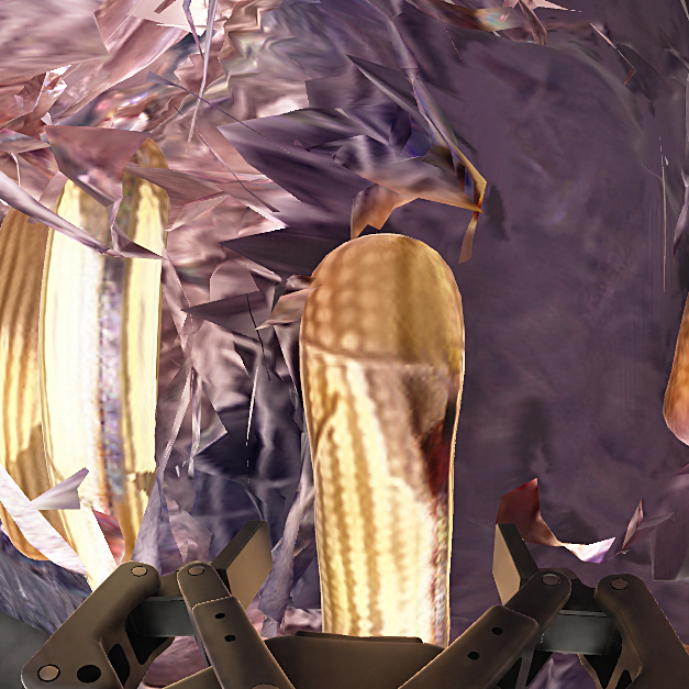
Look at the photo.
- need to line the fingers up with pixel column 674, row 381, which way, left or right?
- right
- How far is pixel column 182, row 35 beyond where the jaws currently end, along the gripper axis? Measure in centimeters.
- approx. 2.0 cm
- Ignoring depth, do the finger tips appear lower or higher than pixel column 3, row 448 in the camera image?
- lower
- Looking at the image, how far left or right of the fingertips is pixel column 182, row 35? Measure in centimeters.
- left: 11.4 cm
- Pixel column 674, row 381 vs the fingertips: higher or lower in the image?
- higher
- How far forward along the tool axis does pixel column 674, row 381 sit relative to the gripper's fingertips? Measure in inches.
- approx. 0.6 in
